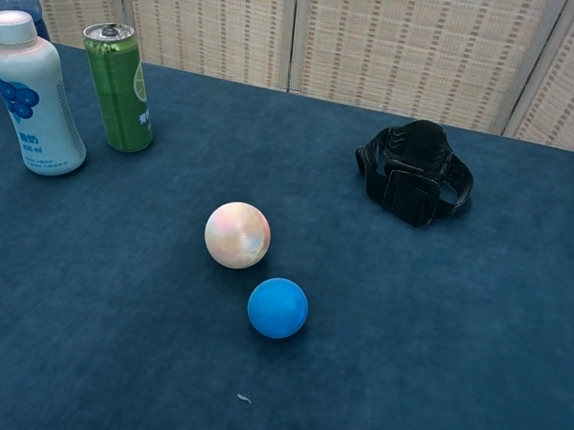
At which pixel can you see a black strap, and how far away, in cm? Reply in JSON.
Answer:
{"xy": [409, 192], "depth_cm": 46.9}

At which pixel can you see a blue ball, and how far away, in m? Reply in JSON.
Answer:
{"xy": [272, 307], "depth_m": 0.338}

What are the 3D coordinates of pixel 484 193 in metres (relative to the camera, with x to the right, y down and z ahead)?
(0.253, -0.027, 0.542)

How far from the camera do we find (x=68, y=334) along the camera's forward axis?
1.152ft

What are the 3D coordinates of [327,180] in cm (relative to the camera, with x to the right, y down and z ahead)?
(5.2, -4.4, 53.7)

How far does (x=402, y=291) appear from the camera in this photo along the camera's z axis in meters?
0.413

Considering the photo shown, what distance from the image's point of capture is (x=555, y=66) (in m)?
0.753

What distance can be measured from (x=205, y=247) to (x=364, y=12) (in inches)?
25.49

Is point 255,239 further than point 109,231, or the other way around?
point 109,231

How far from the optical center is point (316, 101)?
69.4 cm

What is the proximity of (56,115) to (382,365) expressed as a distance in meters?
0.417

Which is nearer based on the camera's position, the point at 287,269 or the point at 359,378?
the point at 359,378

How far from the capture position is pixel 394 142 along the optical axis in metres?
0.551

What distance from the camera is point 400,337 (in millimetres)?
375

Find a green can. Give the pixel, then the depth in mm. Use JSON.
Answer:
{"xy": [107, 65], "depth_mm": 465}

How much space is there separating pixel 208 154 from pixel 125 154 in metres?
0.104

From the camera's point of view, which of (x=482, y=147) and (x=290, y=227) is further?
(x=482, y=147)

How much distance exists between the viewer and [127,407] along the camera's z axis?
1.024ft

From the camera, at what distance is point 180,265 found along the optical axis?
415 mm

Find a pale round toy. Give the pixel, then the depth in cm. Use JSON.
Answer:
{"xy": [242, 230], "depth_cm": 37.6}

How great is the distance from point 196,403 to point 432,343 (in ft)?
0.675
